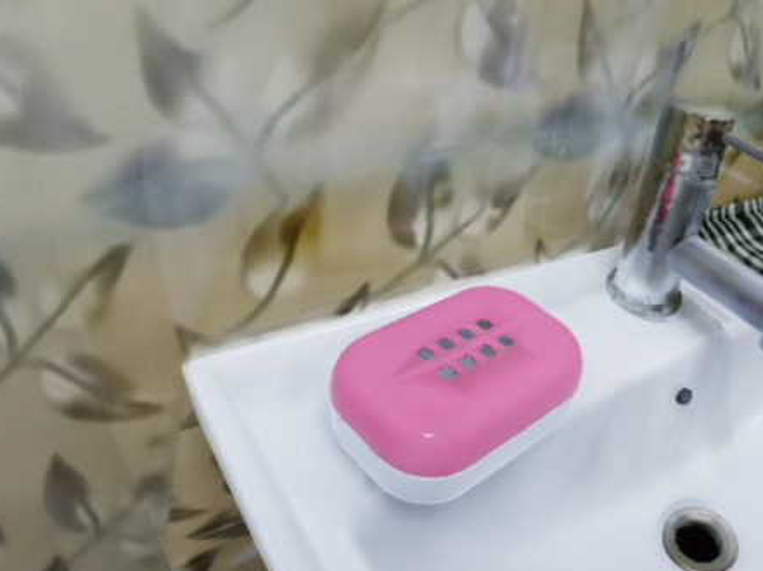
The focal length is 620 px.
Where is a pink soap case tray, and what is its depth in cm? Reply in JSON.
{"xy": [393, 397], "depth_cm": 24.5}
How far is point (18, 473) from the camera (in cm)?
27.3
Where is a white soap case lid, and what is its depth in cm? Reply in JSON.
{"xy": [447, 490], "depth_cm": 24.9}
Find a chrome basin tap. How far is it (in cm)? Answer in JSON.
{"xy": [680, 141], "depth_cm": 32.0}
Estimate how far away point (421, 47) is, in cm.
27.2
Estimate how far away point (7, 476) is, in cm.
27.0
